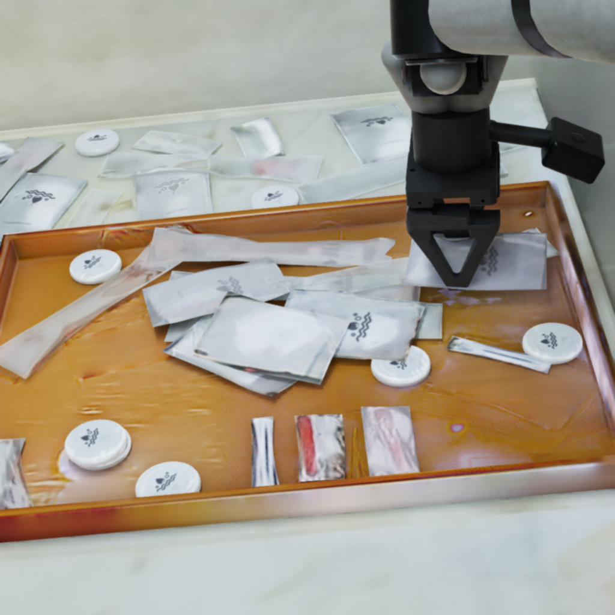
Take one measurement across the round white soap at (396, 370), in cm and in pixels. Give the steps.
Real span ≈ 4.2 cm
Edge pixels: (376, 377), (429, 359)
Span in the image = √((429 - 376)² + (377 - 359)²) = 56 px
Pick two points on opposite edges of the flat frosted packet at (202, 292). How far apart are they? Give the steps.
Real span ≈ 11.2 cm
Edge pixels: (146, 306), (282, 274)
Span in the image = √((282 - 146)² + (306 - 274)²) = 140 px
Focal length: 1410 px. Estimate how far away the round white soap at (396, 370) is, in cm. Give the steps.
Distance = focal length × real span / span in the image = 1410 × 4.2 / 56 = 105.8 cm
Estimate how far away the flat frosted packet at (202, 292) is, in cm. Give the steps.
Distance = focal length × real span / span in the image = 1410 × 11.2 / 140 = 112.8 cm
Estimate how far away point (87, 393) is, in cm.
104.9
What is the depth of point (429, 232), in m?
1.023
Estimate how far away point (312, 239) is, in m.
1.189
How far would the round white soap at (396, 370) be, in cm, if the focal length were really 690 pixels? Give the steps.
Distance = focal length × real span / span in the image = 690 × 4.2 / 56 = 51.8 cm
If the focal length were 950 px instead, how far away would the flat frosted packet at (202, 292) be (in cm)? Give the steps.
Distance = focal length × real span / span in the image = 950 × 11.2 / 140 = 76.0 cm
